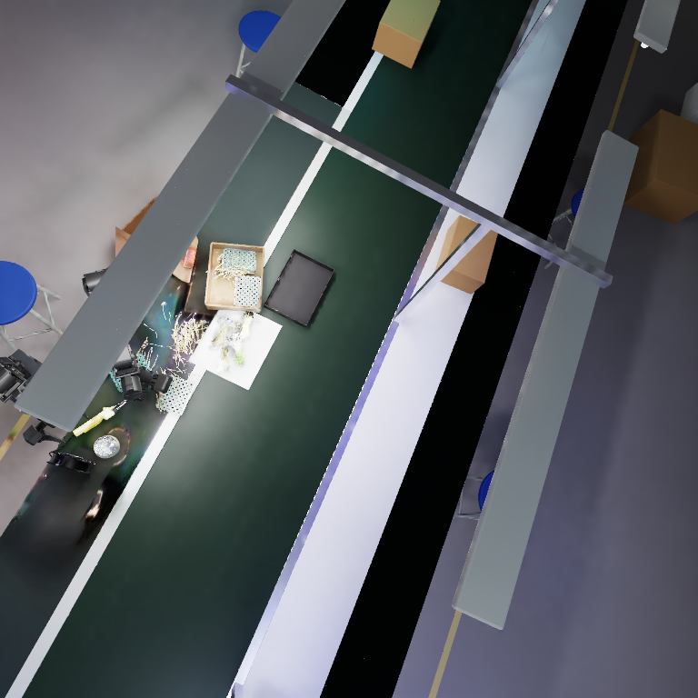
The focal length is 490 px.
**Camera-wise, the point at (503, 400) or the light brown box at pixel (218, 292), which is closer? Tell me briefly.**
The light brown box at pixel (218, 292), I think.

**Check whether the distance from the camera to the circuit board at pixel (255, 304) exceeds 0.9 m. Yes or no?**
yes

**The black tray at pixel (295, 280): more than 4 m from the lens or not? Yes or no?**
no

**The point at (84, 614) is how far from the camera? Tell me briefly.**
1.59 m or so.

**i need the depth for the point at (74, 149)
Answer in a sentence.**
The point at (74, 149) sits about 2.70 m away.

**At what distance from the camera does the point at (97, 238) appear? Tell me briefly.**
Looks like 2.60 m.

